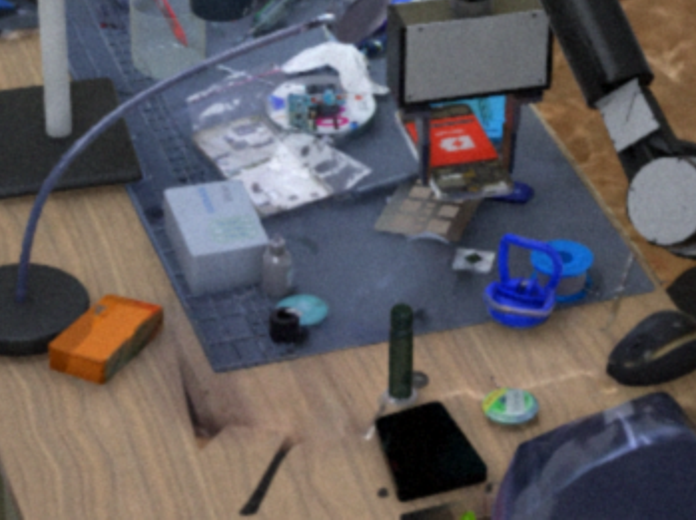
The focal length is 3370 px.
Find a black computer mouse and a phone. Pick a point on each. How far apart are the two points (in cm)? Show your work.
Black computer mouse: pixel (645, 363), depth ≈ 289.3 cm
Phone: pixel (451, 136), depth ≈ 310.7 cm
Gap in the image plane ≈ 25.8 cm
Depth gap = 310.7 − 289.3 = 21.4 cm
Straight-line distance = √(gap in the image plane² + depth gap²) = √(25.8² + 21.4²) = 33.5 cm
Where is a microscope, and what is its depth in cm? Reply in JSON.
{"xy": [32, 116], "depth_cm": 321.1}
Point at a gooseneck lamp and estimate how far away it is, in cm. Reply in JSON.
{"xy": [40, 307], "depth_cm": 293.5}
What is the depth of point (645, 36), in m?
4.821
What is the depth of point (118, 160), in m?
3.149
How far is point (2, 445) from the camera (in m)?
2.806
